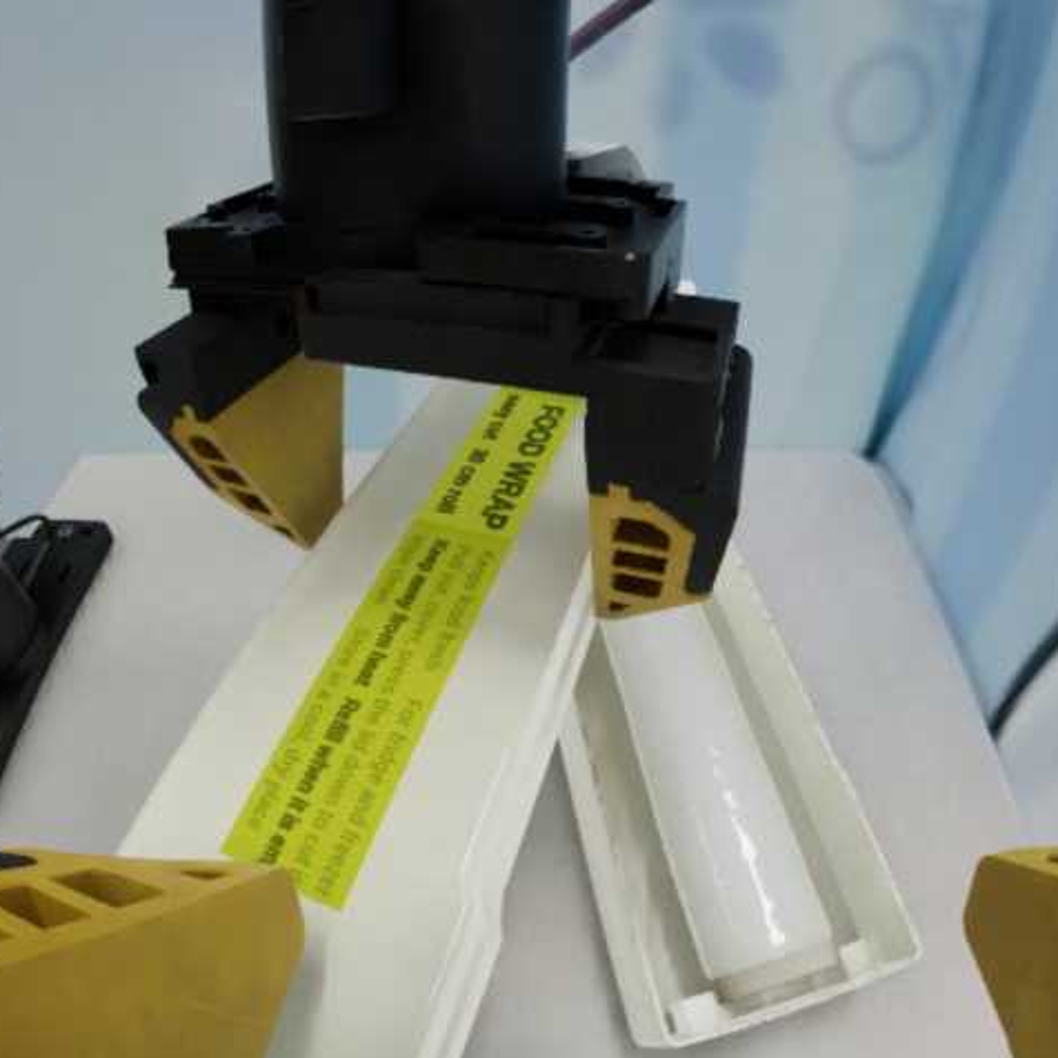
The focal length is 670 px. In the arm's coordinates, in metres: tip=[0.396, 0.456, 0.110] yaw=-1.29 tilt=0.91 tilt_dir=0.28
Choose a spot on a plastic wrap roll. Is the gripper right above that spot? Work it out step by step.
Plastic wrap roll: at (723, 794)
Where the gripper would land: (616, 1001)
Gap right in the image ≈ 0.033 m
Gap up in the image ≈ 0.061 m
Image right, in the arm's axes = (cos(yaw), sin(yaw)) = (cos(-1.29), sin(-1.29)) = (0.277, -0.961)
Image up, in the arm's axes = (-sin(yaw), cos(yaw)) = (0.961, 0.277)
Move = gap right · image right + gap up · image up = 0.033 · (0.277, -0.961) + 0.061 · (0.961, 0.277) = (0.068, -0.015) m
Target = tip + move = (0.396, 0.456) + (0.068, -0.015) = (0.464, 0.441) m
Length of the move = √(0.068² + (-0.015)²) = 0.070 m
Lined up (within 0.02 m)? 0.070 ≥ 0.02, so no
